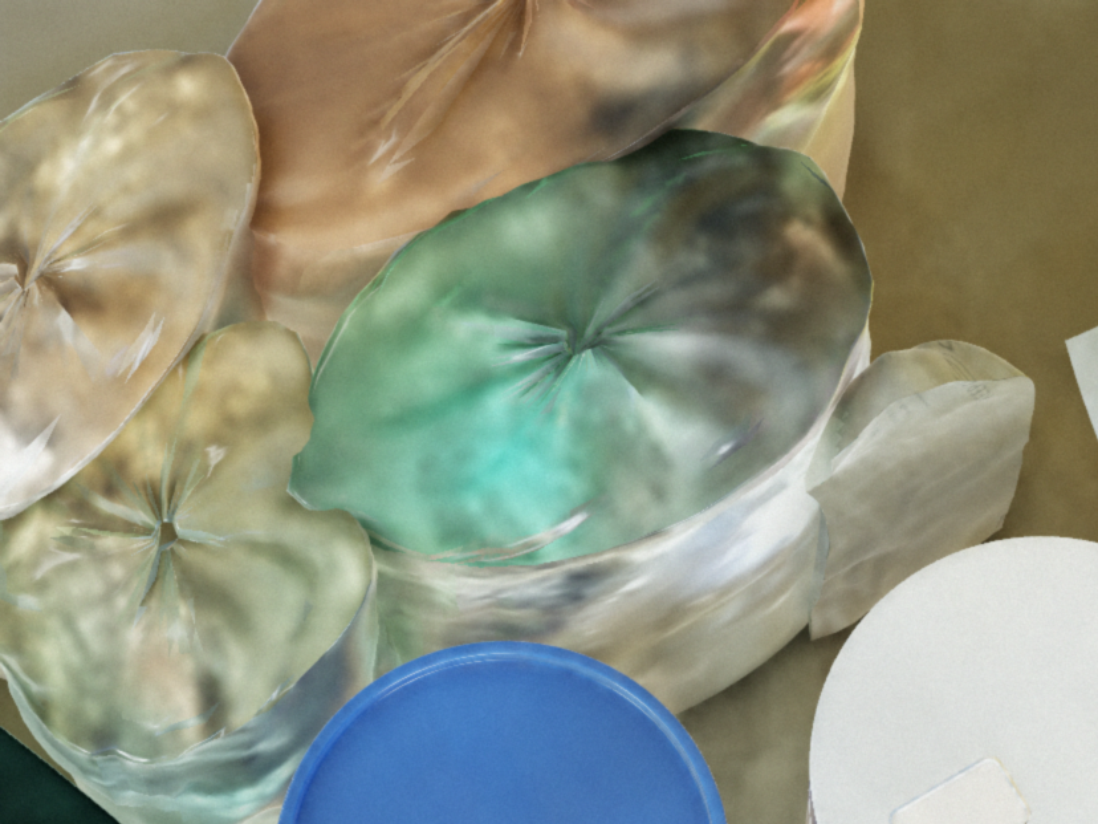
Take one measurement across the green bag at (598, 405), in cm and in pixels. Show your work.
Actual size ~ 8.7 cm
Edge pixels: (324, 345), (814, 453)
Size in pixels = sqrt((814 - 324)**2 + (453 - 345)**2) = 502 px
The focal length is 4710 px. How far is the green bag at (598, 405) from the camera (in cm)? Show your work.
Depth = focal length * actual size / size in pixels = 4710 * 8.7 / 502 = 81.6 cm
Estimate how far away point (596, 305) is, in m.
0.82
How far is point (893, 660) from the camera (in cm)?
83.4
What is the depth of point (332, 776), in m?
0.77
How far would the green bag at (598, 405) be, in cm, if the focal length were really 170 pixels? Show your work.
Depth = focal length * actual size / size in pixels = 170 * 8.7 / 502 = 2.9 cm
